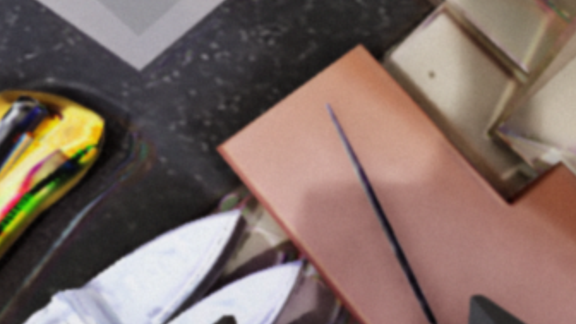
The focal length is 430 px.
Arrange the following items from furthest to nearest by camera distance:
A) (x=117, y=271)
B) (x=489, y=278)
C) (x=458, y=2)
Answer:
(x=458, y=2) > (x=117, y=271) > (x=489, y=278)

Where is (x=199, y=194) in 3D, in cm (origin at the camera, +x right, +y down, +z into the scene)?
(-3.5, 1.4, 18.8)

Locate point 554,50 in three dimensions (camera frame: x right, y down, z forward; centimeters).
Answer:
(7.3, -3.1, 11.2)

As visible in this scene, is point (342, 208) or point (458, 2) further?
point (458, 2)

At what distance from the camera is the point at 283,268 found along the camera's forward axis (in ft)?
0.492

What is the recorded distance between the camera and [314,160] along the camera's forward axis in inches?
6.13

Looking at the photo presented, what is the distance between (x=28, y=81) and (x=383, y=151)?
0.165 meters

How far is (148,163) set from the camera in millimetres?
196

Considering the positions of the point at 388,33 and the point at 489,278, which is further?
the point at 388,33

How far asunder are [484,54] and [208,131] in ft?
0.413

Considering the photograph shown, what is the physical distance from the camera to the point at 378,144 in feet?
0.503

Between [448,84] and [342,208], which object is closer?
[342,208]

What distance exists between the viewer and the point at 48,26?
225mm

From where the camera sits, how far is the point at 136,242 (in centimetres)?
18.7

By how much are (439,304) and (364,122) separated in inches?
2.73

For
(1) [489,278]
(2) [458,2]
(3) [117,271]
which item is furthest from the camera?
(2) [458,2]

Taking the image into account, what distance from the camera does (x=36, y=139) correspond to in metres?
0.187

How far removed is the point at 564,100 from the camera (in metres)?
0.162

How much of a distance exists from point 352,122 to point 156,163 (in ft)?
0.291

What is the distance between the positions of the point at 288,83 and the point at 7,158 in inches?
4.44

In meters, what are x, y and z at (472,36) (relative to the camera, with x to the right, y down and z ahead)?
(0.083, -0.056, 0.189)

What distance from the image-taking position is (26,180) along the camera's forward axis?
7.23 inches
